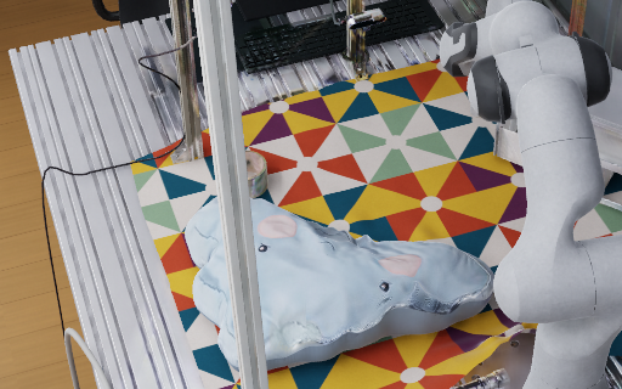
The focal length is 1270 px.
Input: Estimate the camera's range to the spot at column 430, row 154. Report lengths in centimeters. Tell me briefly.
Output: Looks like 255 cm.
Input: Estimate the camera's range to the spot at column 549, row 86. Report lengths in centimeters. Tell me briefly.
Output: Looks like 182 cm.
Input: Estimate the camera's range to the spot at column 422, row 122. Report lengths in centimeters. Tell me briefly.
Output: Looks like 262 cm.
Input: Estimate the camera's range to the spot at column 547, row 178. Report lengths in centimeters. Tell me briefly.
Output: Looks like 180 cm.
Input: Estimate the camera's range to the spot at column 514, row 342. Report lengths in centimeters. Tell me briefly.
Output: Looks like 219 cm.
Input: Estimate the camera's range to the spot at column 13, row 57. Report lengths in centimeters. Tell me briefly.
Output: Looks like 283 cm.
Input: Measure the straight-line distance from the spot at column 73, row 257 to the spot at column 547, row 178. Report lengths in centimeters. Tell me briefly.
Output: It's about 100 cm.
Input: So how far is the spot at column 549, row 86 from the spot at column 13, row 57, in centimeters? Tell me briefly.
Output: Around 143 cm, point to point.
